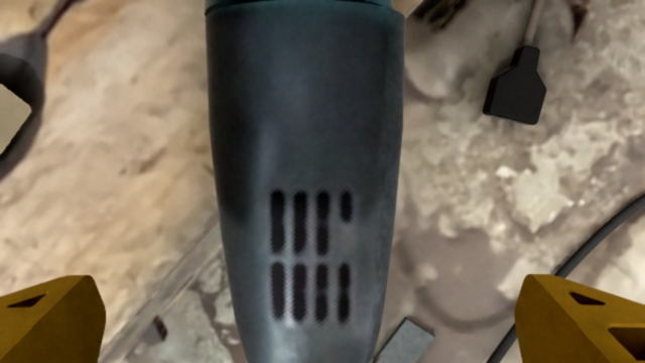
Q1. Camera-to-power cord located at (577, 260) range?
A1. It's 33.7cm away.

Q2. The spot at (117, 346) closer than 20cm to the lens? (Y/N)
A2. N.

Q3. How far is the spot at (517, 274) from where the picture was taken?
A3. The spot at (517, 274) sits about 34.4cm away.

